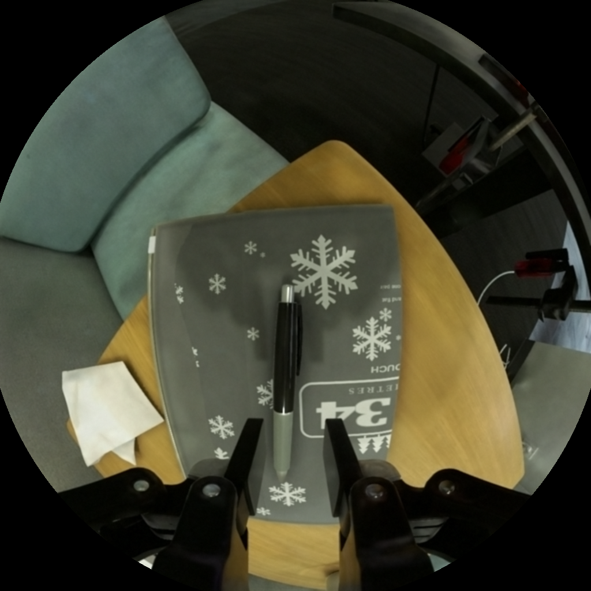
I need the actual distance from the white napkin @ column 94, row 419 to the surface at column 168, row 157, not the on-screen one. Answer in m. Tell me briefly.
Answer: Straight line: 0.641 meters.
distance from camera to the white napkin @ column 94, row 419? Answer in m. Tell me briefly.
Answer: Looks like 0.112 meters.
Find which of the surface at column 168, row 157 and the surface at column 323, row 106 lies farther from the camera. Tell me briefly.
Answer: Farther: the surface at column 323, row 106
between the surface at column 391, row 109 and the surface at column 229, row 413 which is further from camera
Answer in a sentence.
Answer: The surface at column 391, row 109 is deeper.
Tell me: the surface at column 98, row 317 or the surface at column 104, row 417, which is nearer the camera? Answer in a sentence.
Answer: The closer one is the surface at column 104, row 417.
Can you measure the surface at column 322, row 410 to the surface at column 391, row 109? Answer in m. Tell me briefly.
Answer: Approximately 1.524 meters.
